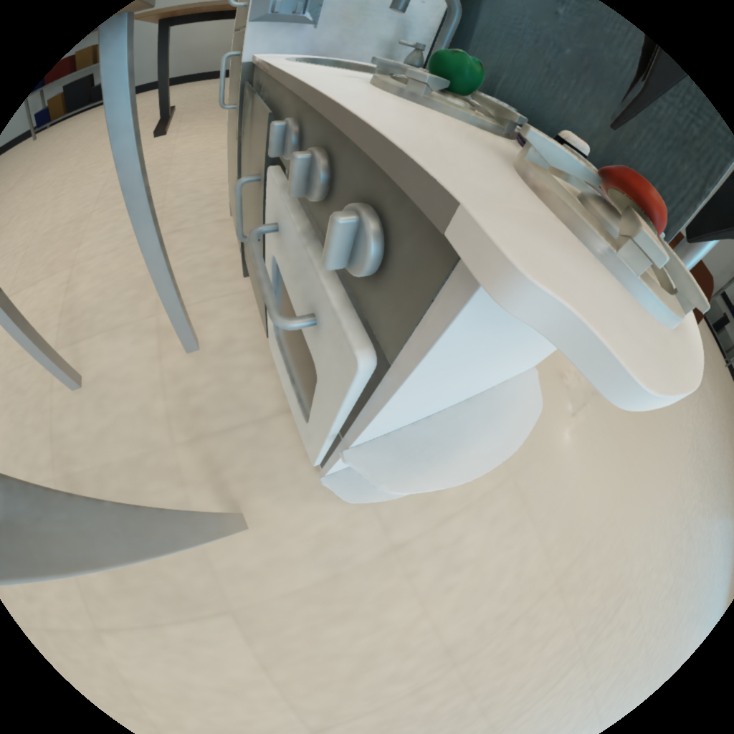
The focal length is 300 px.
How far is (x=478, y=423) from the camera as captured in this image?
12.29 inches

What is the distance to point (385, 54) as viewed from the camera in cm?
30.1

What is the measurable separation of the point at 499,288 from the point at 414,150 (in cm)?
5.9

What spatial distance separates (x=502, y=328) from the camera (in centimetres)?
13.6

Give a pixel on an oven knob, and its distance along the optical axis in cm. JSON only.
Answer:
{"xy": [343, 248], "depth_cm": 13.1}

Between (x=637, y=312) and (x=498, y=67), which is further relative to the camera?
(x=498, y=67)

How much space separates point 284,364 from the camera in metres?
0.405

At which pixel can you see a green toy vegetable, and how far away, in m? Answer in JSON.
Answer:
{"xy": [457, 72], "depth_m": 0.137}

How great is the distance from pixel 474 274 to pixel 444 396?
169 mm

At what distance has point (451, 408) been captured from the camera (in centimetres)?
31.2

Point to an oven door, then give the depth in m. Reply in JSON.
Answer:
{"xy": [314, 349], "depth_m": 0.231}

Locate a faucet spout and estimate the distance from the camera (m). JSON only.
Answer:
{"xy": [444, 37], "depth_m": 0.211}

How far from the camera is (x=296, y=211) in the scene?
0.202 metres

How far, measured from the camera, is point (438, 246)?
0.314 feet

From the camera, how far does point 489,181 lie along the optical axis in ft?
0.287

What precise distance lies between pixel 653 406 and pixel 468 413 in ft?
0.823

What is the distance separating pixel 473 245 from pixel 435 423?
24.9cm

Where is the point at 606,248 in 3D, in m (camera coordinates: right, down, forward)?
(0.091, -0.045, 0.081)

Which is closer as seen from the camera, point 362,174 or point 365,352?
point 362,174

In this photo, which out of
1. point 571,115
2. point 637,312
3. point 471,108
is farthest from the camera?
point 571,115

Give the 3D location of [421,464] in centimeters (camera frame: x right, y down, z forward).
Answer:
(5.2, 9.4, 27.5)
